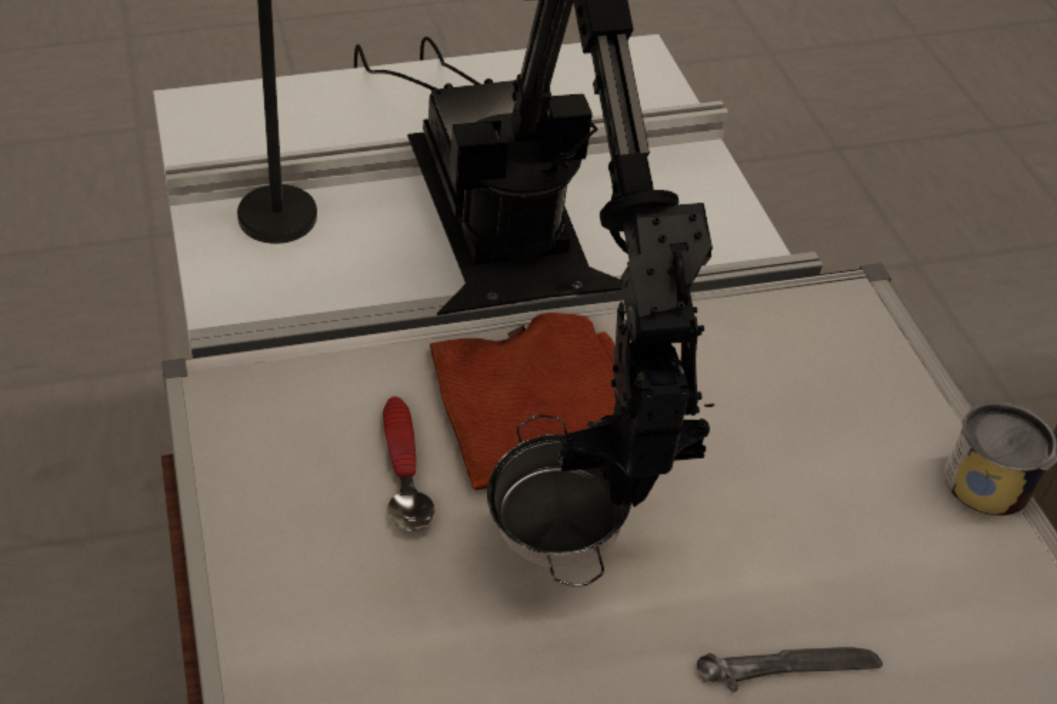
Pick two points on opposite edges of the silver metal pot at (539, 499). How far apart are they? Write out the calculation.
Real span ≈ 9.9 cm
Opposite edges: (505, 452), (605, 552)
Span in the image = √((605 - 505)² + (552 - 452)²) = 141 px
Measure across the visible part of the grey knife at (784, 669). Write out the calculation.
Real span ≈ 12.5 cm
Opposite edges: (700, 673), (882, 665)
Span in the image = √((882 - 700)² + (673 - 665)²) = 182 px
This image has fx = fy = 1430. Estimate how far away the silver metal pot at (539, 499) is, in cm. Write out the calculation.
Distance = focal length · real span / span in the image = 1430 · 9.9 / 141 = 100.4 cm
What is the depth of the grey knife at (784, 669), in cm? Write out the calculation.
Distance = focal length · real span / span in the image = 1430 · 12.5 / 182 = 98.2 cm
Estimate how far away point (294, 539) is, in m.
1.058
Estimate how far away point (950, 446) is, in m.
1.109
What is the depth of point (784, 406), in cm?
114.2
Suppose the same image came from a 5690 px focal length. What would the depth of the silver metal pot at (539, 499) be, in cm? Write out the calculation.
Distance = focal length · real span / span in the image = 5690 · 9.9 / 141 = 399.5 cm
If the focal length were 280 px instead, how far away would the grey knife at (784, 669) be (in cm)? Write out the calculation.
Distance = focal length · real span / span in the image = 280 · 12.5 / 182 = 19.2 cm
